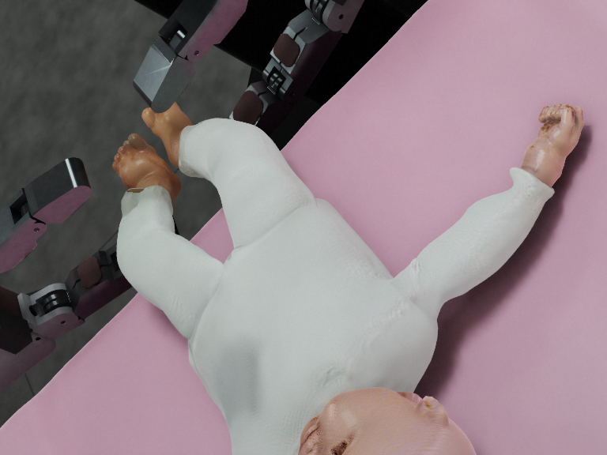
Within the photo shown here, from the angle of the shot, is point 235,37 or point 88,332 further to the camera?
point 88,332

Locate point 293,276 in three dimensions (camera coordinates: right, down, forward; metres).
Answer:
(-0.007, 0.036, 1.006)

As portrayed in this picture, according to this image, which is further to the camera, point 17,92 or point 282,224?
point 17,92

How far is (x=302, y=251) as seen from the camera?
1.016 m

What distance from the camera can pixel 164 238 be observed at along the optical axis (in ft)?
3.638

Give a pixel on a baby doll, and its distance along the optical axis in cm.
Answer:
(329, 308), 97.4 cm

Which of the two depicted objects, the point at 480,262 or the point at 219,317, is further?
the point at 219,317

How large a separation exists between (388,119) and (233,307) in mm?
193

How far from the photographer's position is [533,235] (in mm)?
980

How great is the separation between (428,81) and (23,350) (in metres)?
0.478

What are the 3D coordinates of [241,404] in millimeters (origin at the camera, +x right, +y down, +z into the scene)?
(-45, 128, 1012)

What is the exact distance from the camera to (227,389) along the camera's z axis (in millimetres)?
1030

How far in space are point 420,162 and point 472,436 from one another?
216 millimetres

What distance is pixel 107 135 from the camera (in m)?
2.456

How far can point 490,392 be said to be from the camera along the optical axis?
3.173 ft

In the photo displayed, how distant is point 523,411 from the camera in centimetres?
94.8

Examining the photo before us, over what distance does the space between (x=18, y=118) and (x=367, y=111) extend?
5.361ft

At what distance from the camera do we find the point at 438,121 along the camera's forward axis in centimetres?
105.8
